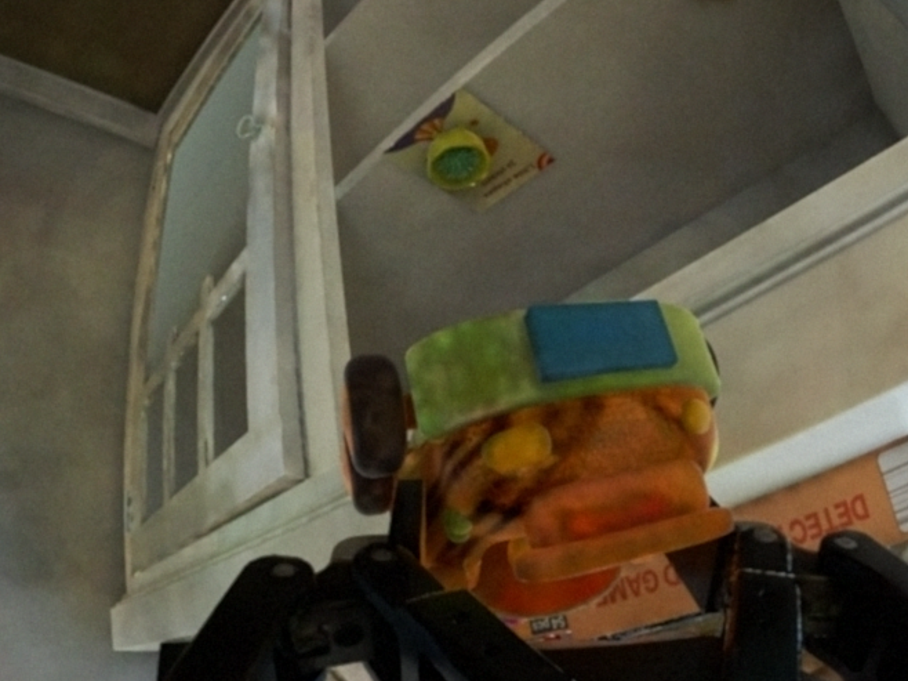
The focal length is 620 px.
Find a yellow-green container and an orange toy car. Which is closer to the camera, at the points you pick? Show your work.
Yellow-green container: pixel (460, 134), depth ≈ 53.0 cm
Orange toy car: pixel (530, 475), depth ≈ 11.8 cm
Comparison: 11.8 < 53.0
Closer to the camera: orange toy car
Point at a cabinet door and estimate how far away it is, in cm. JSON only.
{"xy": [215, 228], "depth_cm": 75.5}
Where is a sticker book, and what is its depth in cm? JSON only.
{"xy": [507, 163], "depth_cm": 59.8}
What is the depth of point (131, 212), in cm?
106.7
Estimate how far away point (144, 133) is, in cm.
114.1
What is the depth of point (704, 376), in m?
0.131
